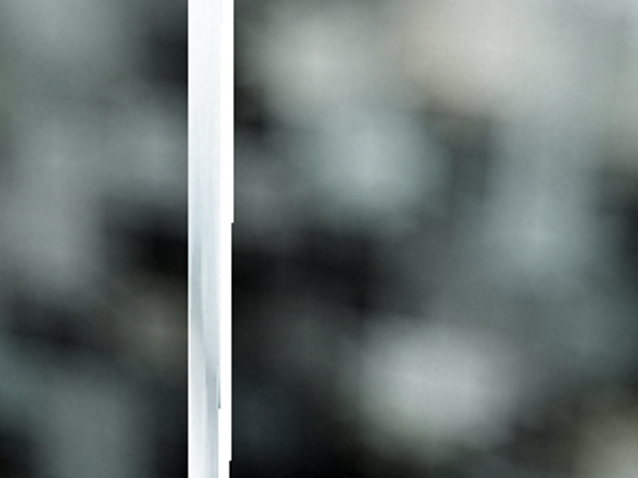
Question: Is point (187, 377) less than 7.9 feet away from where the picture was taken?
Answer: yes

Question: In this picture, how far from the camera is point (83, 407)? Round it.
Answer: 5 feet

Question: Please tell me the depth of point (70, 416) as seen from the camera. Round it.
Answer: 5 feet

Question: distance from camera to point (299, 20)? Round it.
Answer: 4 feet

